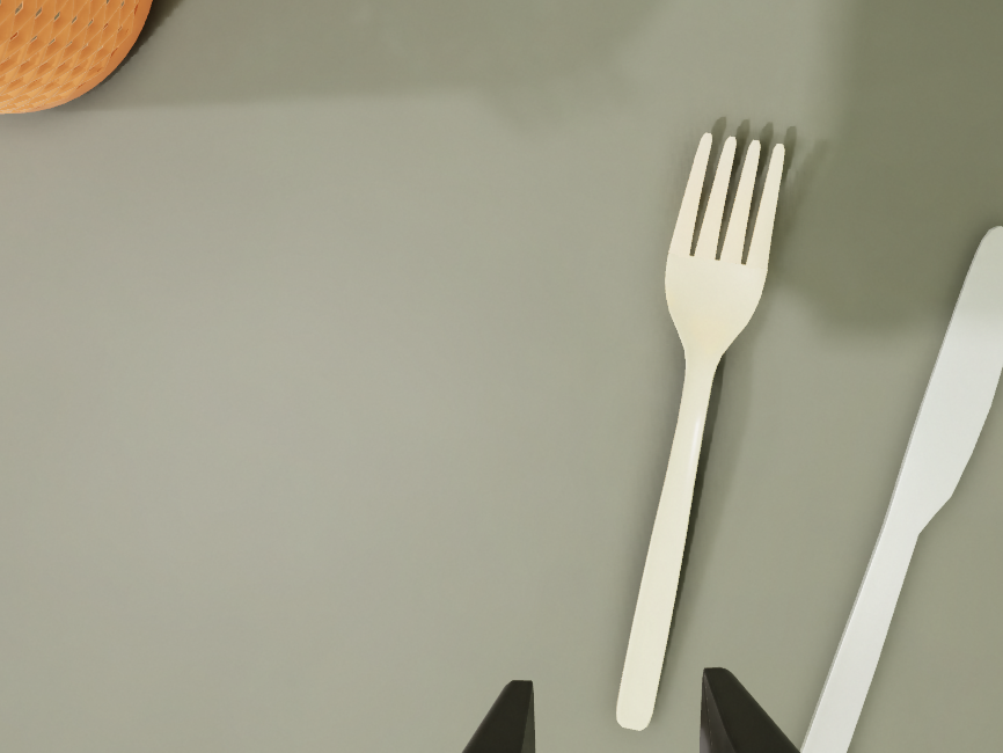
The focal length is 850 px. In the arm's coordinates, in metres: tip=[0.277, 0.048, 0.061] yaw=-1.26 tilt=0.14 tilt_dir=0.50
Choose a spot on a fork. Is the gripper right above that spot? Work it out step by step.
Fork: pixel (697, 291)
Going straight down, the gripper lands at: (613, 420)
Offset right in the picture: about 0.020 m
Offset up in the picture: about 0.034 m
Picture right, in the arm's axes = (cos(yaw), sin(yaw)) = (cos(-1.26), sin(-1.26)) = (0.306, -0.952)
Picture up, in the arm's axes = (-sin(yaw), cos(yaw)) = (0.952, 0.306)
Move = offset right * picture right + offset up * picture up = 0.020 * (0.306, -0.952) + 0.034 * (0.952, 0.306) = (0.038, -0.009) m
New position = tip + move = (0.277, 0.048) + (0.038, -0.009) = (0.315, 0.039) m
Length of the move = sqrt(0.038^2 + (-0.009)^2) = 0.039 m
Lined up (within 0.02 m)? 0.039 >= 0.02, so no
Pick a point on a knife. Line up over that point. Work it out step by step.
Knife: pixel (965, 384)
Going straight down, the gripper lands at: (613, 420)
Offset right in the picture: about 0.087 m
Offset up in the picture: about 0.011 m
Picture right, in the arm's axes = (cos(yaw), sin(yaw)) = (cos(-1.26), sin(-1.26)) = (0.306, -0.952)
Picture up, in the arm's axes = (-sin(yaw), cos(yaw)) = (0.952, 0.306)
Move = offset right * picture right + offset up * picture up = 0.087 * (0.306, -0.952) + 0.011 * (0.952, 0.306) = (0.037, -0.079) m
New position = tip + move = (0.277, 0.048) + (0.037, -0.079) = (0.314, -0.031) m
Length of the move = sqrt(0.037^2 + (-0.079)^2) = 0.087 m
Lined up before moving (within 0.02 m)? 0.087 >= 0.02, so no
